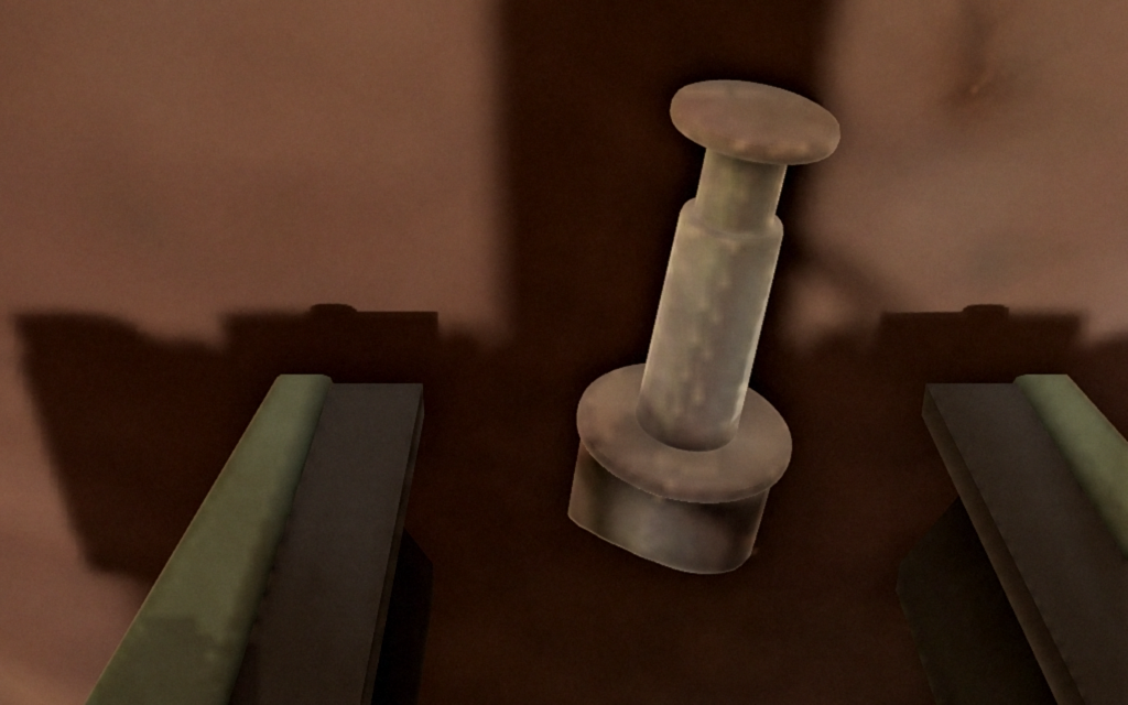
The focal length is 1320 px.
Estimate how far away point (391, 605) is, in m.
0.106
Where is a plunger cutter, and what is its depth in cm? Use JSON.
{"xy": [647, 447], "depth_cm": 11.6}
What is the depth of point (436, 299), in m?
0.124
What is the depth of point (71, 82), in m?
0.110
